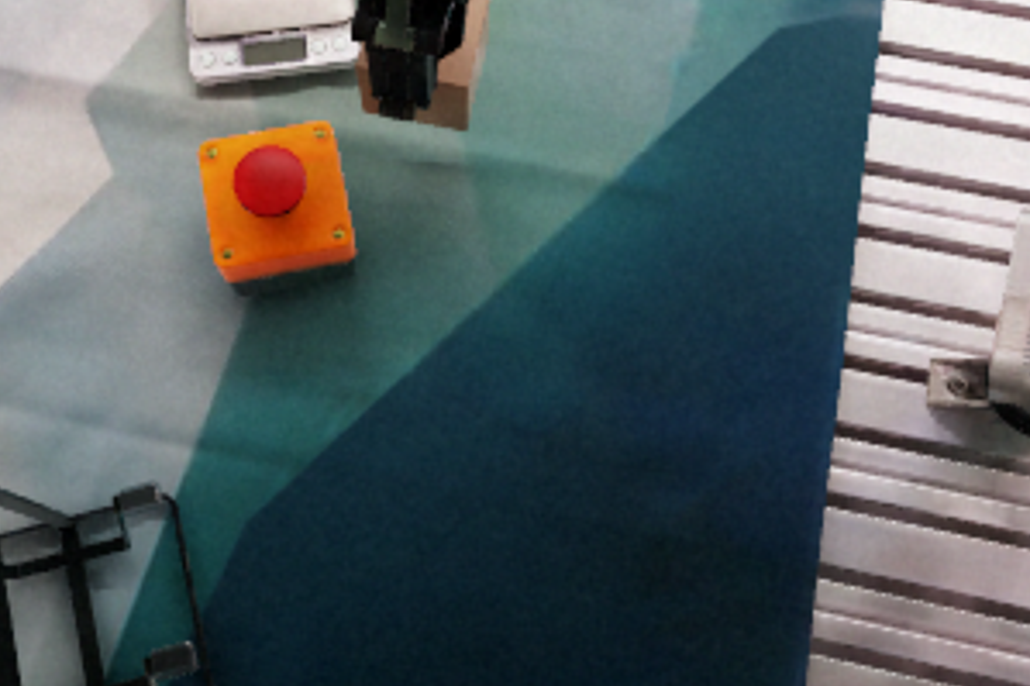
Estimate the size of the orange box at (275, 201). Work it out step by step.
True size ≈ 9.4 cm
Endpoints: (262, 131), (291, 288)
Size in the image = √((291 − 262)² + (288 − 131)²) = 160 px
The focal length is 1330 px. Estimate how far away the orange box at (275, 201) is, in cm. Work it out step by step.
Distance = focal length × true size / size in the image = 1330 × 9.4 / 160 = 78.1 cm
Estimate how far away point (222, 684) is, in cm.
72.4
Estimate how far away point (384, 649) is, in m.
0.724
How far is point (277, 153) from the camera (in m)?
0.718
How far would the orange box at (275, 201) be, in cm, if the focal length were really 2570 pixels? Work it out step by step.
Distance = focal length × true size / size in the image = 2570 × 9.4 / 160 = 151.0 cm
